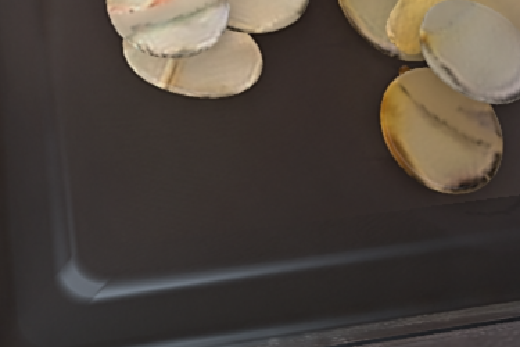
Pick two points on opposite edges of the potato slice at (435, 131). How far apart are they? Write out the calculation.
Real span ≈ 4.7 cm
Opposite edges: (383, 100), (497, 169)
Span in the image = √((497 - 383)² + (169 - 100)²) = 133 px
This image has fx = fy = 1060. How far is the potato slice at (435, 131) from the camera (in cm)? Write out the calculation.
Depth = focal length × real span / span in the image = 1060 × 4.7 / 133 = 37.5 cm
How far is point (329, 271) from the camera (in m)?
0.35
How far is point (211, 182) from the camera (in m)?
0.36
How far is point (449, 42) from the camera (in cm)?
37.5
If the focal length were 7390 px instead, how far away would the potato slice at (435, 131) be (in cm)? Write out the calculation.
Depth = focal length × real span / span in the image = 7390 × 4.7 / 133 = 261.2 cm
